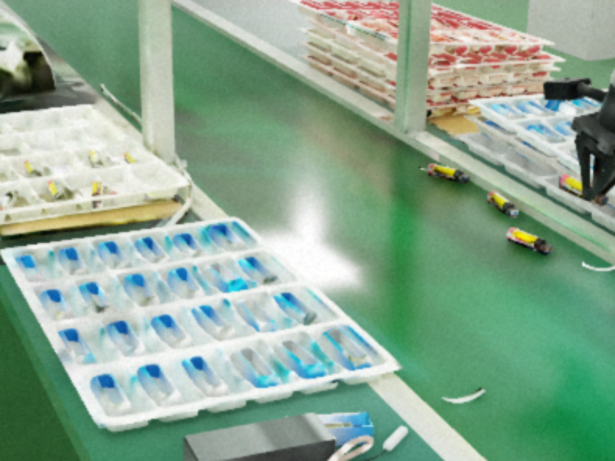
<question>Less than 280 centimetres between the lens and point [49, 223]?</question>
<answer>Yes</answer>
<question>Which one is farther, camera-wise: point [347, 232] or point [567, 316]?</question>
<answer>Point [347, 232]</answer>
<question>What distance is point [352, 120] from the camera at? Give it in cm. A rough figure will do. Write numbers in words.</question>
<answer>Two hundred seventeen centimetres</answer>
